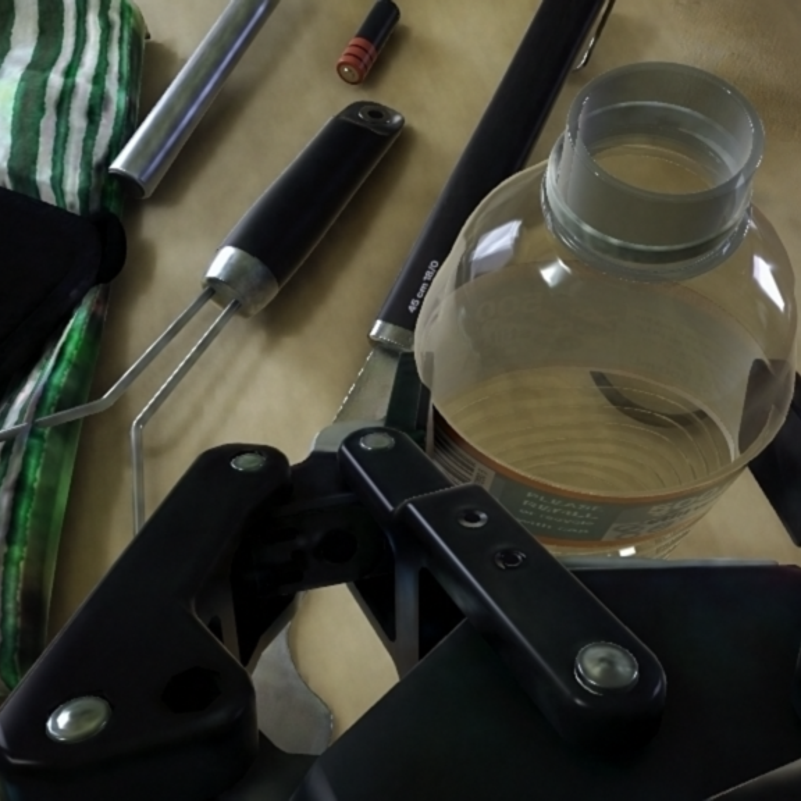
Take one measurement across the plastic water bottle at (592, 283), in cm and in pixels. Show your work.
Actual size ~ 6.3 cm
Opposite edges: (489, 193), (771, 439)
Size in the image = sqrt((771 - 489)**2 + (439 - 193)**2) = 374 px
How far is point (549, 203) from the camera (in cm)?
11.5
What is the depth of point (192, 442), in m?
0.31
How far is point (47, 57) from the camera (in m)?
0.38
